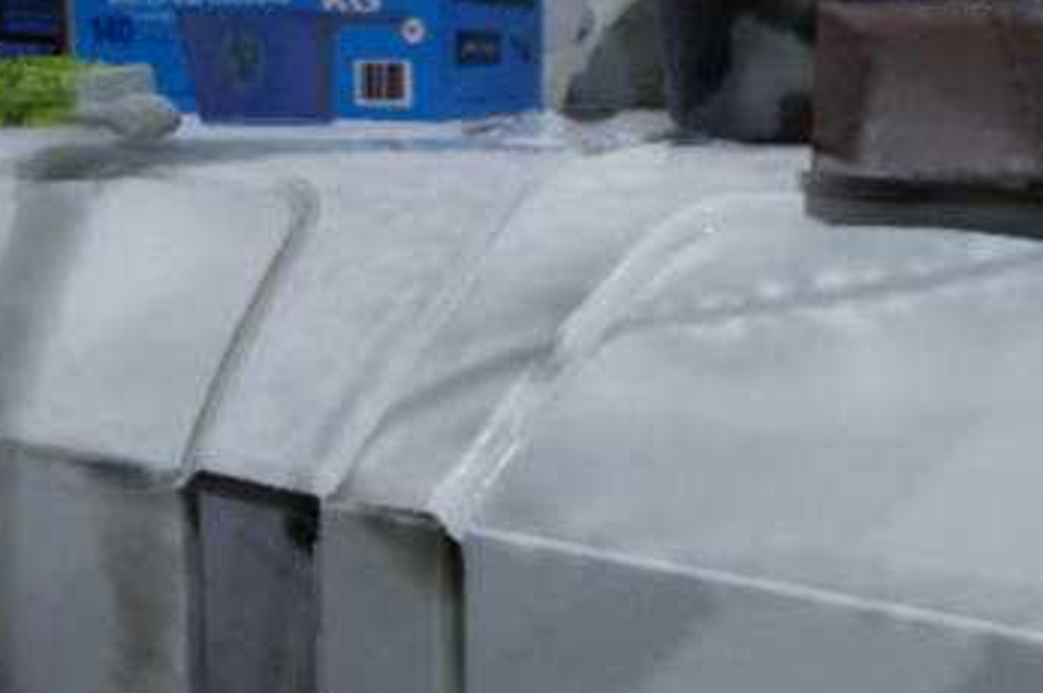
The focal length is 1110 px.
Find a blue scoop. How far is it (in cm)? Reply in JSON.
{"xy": [245, 85], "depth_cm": 61.8}
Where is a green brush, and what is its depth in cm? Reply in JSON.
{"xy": [137, 106], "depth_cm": 48.5}
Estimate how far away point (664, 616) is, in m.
0.291
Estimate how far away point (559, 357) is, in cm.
35.4
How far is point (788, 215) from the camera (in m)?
0.400
